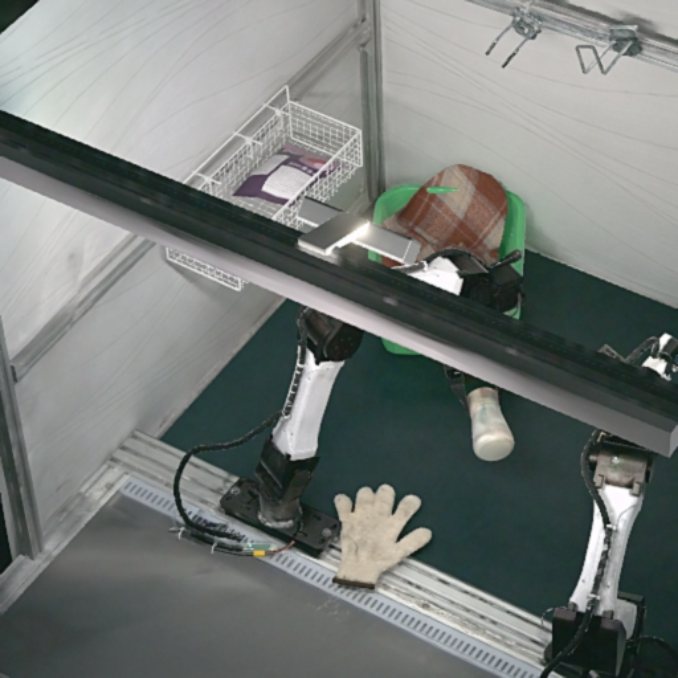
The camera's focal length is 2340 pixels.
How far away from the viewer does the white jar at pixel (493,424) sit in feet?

12.2

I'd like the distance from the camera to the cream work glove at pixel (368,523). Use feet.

12.3

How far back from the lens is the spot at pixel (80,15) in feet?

11.0

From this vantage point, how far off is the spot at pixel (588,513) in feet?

12.4

